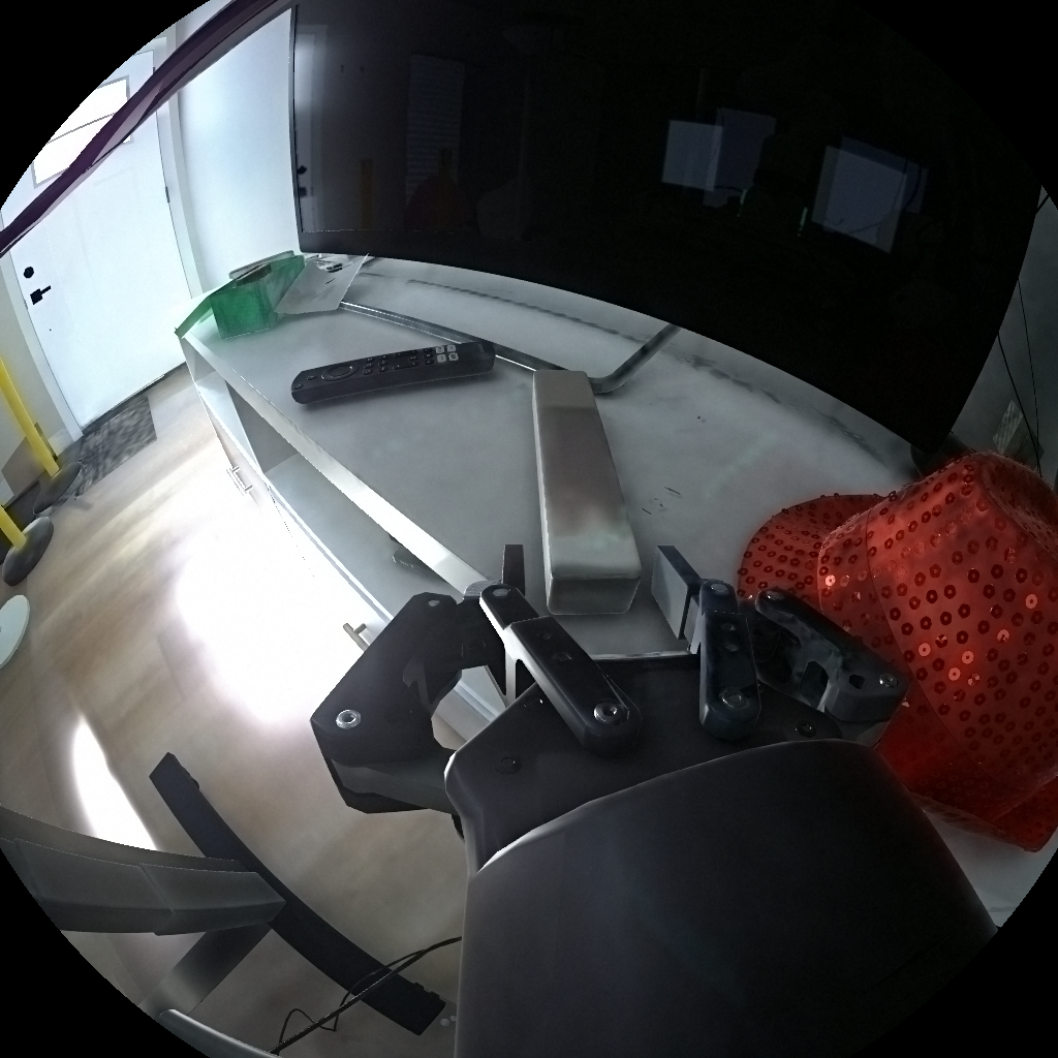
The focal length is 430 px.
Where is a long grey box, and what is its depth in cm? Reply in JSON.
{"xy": [593, 548], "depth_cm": 15.7}
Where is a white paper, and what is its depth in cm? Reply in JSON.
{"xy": [308, 286], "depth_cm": 46.5}
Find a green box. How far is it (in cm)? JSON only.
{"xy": [247, 308], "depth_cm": 38.4}
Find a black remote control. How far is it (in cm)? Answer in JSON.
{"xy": [477, 363], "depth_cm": 28.5}
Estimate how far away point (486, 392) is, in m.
0.285
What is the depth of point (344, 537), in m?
0.455
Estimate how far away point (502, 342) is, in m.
0.346
